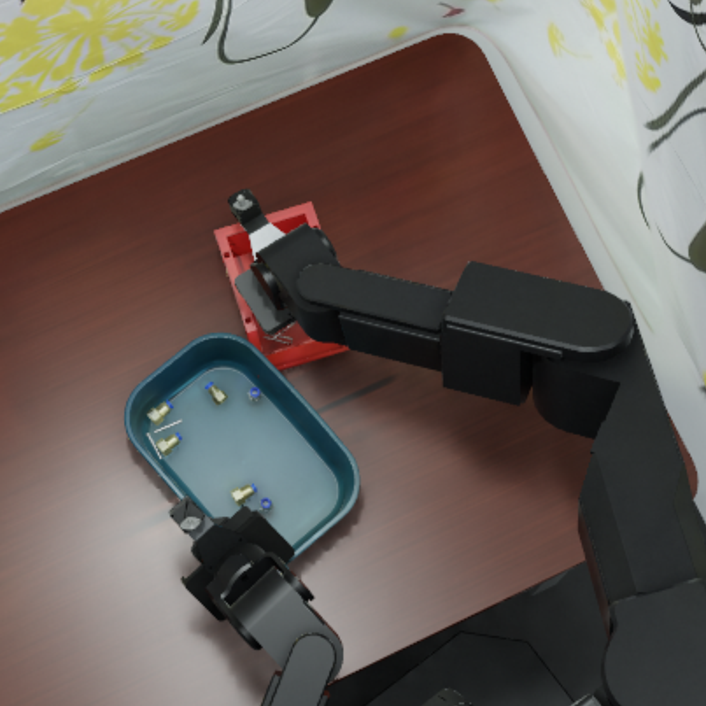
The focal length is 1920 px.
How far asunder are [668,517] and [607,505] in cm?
5.1

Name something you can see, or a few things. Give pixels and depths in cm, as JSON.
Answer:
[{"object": "blue container", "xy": [282, 423], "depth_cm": 205.7}]

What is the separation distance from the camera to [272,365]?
6.585ft

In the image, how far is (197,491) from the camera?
2.033 metres

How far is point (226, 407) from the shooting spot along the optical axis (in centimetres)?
205.9

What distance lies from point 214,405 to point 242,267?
15.9 centimetres

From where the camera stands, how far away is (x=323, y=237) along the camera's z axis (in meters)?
1.859

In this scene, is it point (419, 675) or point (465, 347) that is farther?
point (419, 675)

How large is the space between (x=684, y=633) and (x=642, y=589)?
0.063 m

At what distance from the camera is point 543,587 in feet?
8.963

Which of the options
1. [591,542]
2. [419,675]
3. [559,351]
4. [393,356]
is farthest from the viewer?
[419,675]

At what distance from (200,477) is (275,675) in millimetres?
314

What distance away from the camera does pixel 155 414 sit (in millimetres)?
2037

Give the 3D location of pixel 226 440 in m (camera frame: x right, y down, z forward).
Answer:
(-0.135, 0.093, 2.049)

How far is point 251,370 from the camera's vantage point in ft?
6.758

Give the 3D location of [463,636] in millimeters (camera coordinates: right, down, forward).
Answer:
(142, 366, 2500)

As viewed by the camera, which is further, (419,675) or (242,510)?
(419,675)

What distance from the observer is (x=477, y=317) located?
1.731 metres
